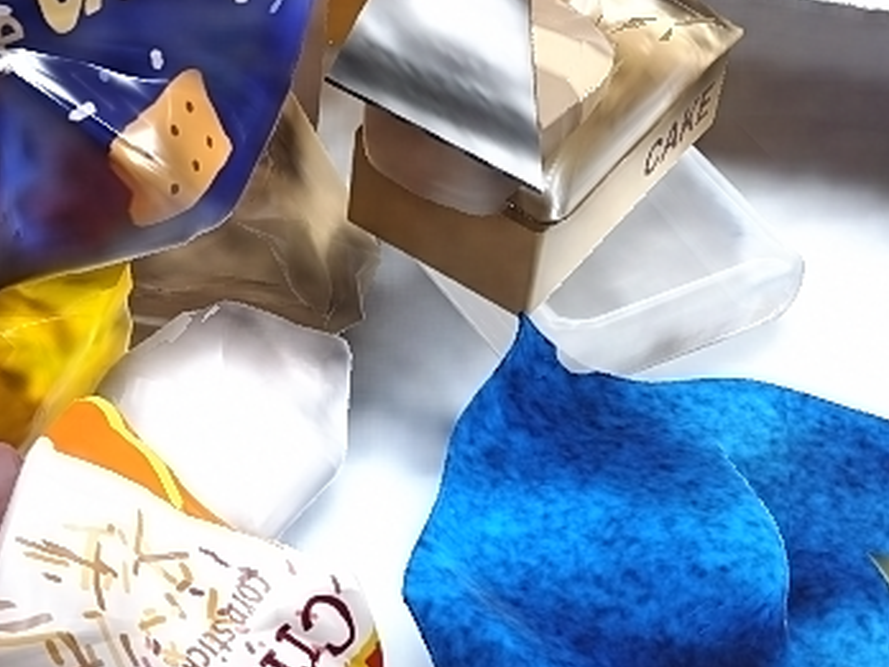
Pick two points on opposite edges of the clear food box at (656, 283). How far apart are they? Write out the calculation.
Physical span ≈ 5.2 cm
Edges: (608, 235), (715, 342)
Span in pixels = √((715 − 608)² + (342 − 235)²) = 151 px
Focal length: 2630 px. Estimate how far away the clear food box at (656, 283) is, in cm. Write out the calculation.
Depth = focal length × physical span ÷ span in pixels = 2630 × 5.2 ÷ 151 = 90.6 cm
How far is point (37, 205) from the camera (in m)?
0.809
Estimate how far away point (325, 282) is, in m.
0.889
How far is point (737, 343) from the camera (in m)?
0.919
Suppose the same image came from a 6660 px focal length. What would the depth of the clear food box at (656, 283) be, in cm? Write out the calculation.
Depth = focal length × physical span ÷ span in pixels = 6660 × 5.2 ÷ 151 = 229.4 cm
